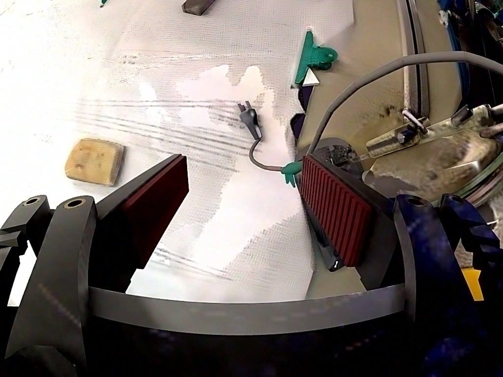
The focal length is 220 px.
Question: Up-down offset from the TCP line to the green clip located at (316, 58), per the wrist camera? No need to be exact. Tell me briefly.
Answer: Around 5in up, I think.

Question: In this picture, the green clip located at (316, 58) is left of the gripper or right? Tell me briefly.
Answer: From what I can see, right.

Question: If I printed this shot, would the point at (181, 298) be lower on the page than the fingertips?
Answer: Yes.

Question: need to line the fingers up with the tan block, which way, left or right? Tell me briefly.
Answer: Left!

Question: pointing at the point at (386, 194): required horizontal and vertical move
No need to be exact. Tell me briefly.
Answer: Move 5in to the right and 1in down.

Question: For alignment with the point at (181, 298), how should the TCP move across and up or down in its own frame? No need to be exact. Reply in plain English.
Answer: 4in to the left and 10in down in the gripper's own frame.

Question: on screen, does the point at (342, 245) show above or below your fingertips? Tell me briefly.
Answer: In the picture, the point at (342, 245) is below the fingertips.

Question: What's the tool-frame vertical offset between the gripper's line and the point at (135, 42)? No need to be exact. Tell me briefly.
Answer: Just 8in up.

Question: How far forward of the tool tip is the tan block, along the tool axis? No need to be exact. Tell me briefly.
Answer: Approximately 8in.

